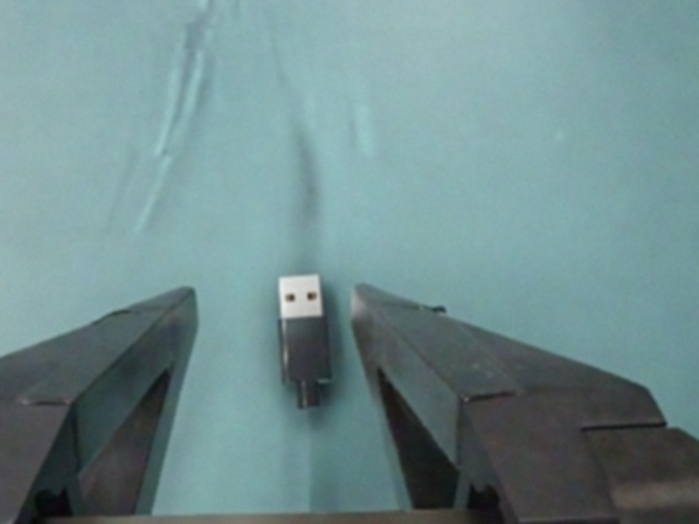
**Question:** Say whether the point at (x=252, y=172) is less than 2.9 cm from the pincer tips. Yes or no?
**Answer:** No

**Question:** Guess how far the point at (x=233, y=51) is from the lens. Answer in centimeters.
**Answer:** Looking through the camera, the point at (x=233, y=51) is about 22.9 cm away.

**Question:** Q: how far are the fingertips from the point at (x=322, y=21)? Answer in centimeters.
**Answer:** Measured from the fingertips, the point at (x=322, y=21) is 11.2 cm away.

